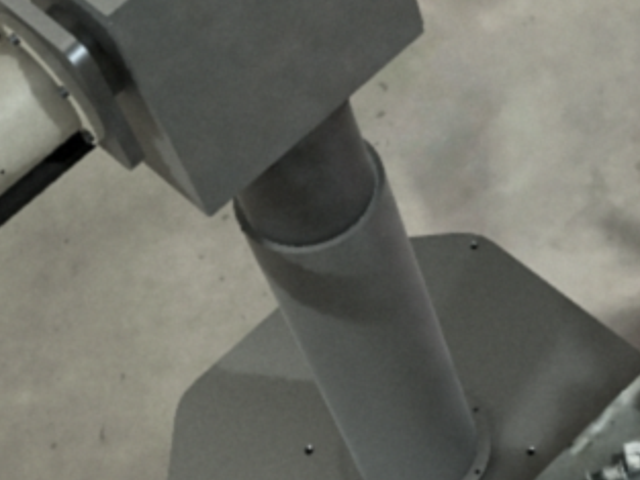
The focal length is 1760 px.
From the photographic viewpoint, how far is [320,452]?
226.1 cm

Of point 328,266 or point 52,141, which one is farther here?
point 328,266

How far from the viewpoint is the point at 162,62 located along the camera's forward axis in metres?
1.412

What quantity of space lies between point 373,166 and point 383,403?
12.83 inches

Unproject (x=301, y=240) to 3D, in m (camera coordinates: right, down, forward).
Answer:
(-0.018, 0.000, 1.727)

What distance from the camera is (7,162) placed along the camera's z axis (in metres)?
1.410

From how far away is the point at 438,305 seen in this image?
2345 millimetres

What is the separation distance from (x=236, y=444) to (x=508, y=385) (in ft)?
1.191

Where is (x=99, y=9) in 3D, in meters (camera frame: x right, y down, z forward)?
(-0.168, -0.175, 1.352)

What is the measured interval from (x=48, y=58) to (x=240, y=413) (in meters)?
1.007

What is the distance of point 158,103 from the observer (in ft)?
4.707

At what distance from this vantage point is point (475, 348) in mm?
2293

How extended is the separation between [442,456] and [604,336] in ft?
0.978

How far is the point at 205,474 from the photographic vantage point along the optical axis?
2283mm

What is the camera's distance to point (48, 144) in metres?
1.430

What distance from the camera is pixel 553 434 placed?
2.195 metres

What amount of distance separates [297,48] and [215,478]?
90.5 centimetres

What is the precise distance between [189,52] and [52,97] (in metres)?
0.115

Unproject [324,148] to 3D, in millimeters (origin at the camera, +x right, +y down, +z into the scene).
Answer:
(4, -85, 1637)
